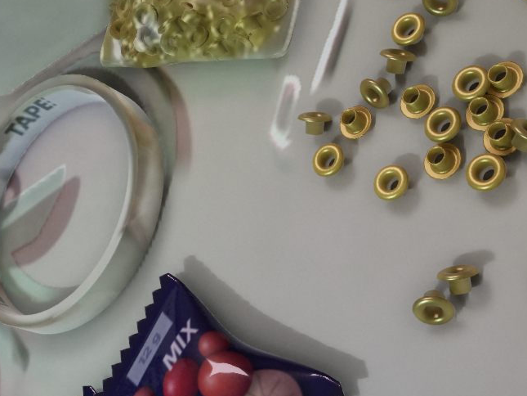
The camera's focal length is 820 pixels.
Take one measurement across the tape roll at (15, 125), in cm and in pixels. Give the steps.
True span ≈ 7.9 cm
Edge pixels: (20, 328), (102, 82)
Span in pixels = √((102 - 20)² + (328 - 82)²) = 259 px
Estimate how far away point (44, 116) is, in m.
0.282
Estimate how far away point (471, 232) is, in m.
0.180
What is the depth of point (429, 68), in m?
0.198
